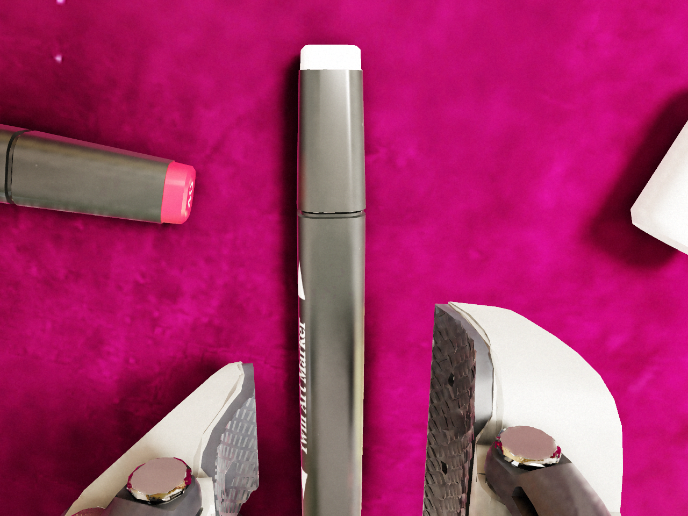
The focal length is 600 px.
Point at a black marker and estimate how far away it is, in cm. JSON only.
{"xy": [321, 446], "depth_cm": 13.8}
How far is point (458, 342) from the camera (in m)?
0.097
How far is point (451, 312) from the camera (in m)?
0.099
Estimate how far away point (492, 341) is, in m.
0.089
